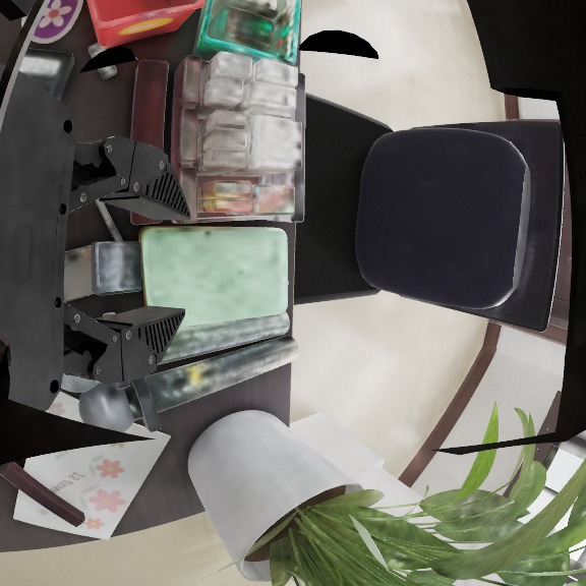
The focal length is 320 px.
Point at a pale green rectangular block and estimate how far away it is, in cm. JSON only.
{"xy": [194, 281], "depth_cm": 26.2}
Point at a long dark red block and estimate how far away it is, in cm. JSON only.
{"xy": [153, 125], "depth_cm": 22.1}
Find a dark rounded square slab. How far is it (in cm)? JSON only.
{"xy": [416, 241], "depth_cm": 57.9}
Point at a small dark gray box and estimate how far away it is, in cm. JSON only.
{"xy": [108, 274], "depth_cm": 22.6}
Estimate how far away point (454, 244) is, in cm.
53.3
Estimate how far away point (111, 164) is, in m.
0.10
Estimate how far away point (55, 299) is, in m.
0.07
